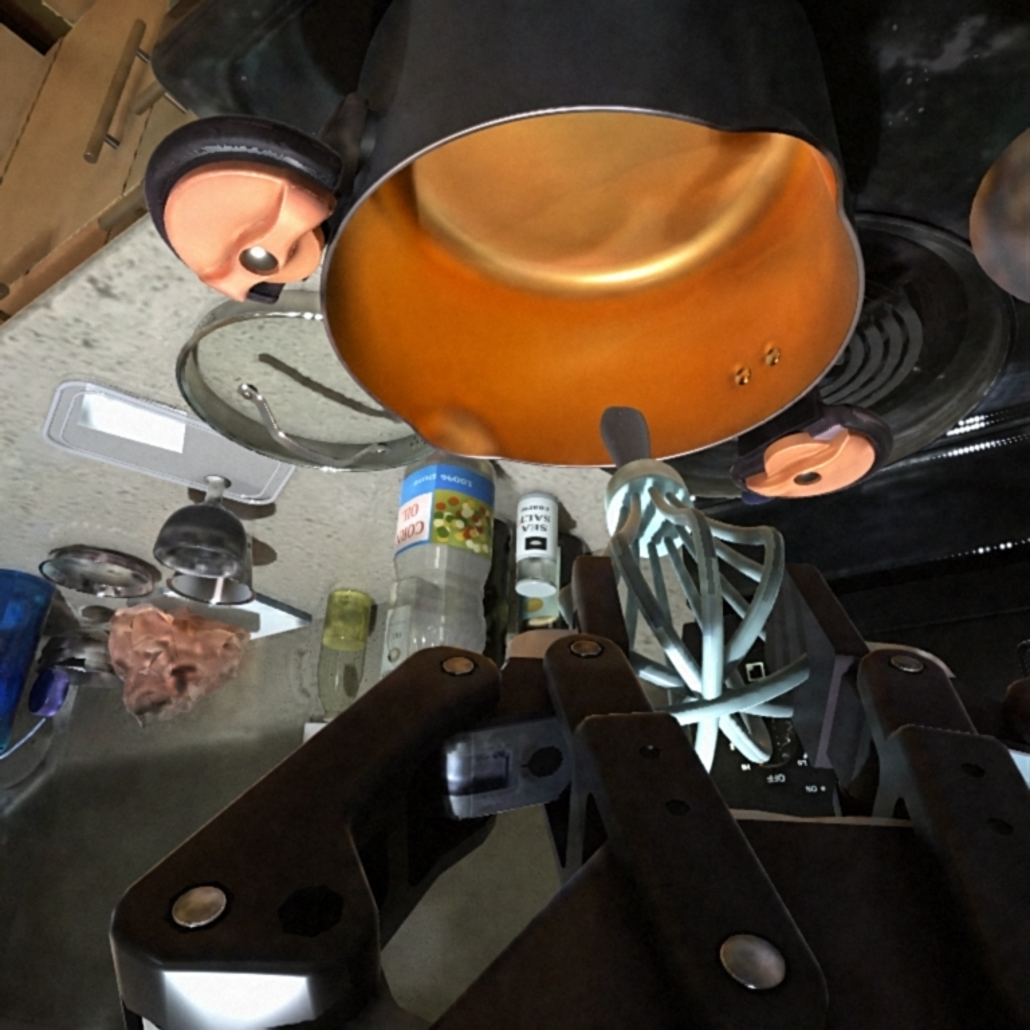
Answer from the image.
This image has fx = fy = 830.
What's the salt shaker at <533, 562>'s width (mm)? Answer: 43 mm.
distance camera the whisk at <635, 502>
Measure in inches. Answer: 8.5 in.
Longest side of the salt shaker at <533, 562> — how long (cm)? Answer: 10.9 cm.
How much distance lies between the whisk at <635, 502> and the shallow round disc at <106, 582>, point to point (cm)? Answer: 110.8 cm.
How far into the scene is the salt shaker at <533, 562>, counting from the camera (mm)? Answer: 836 mm.
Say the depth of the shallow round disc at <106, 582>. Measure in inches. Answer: 45.1 in.
